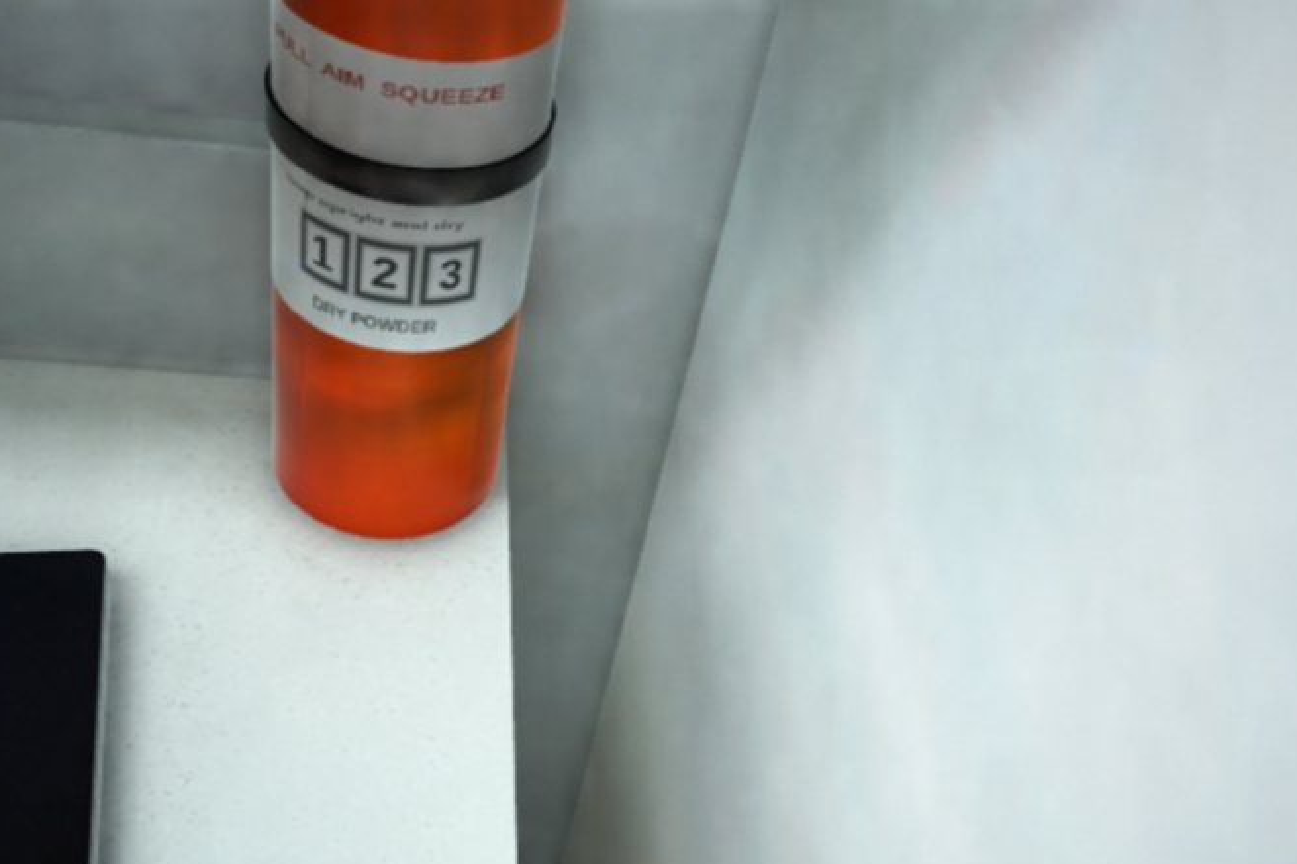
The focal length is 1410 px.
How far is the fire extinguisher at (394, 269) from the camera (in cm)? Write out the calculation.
Physical span ≈ 8.1 cm
Edges: (272, 269), (526, 269)
Span in pixels = 526 - 272 = 254 px
Depth = focal length × physical span / span in pixels = 1410 × 8.1 / 254 = 45.0 cm
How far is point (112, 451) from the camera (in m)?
0.515
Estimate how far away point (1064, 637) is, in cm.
24.8
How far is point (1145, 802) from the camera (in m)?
0.220
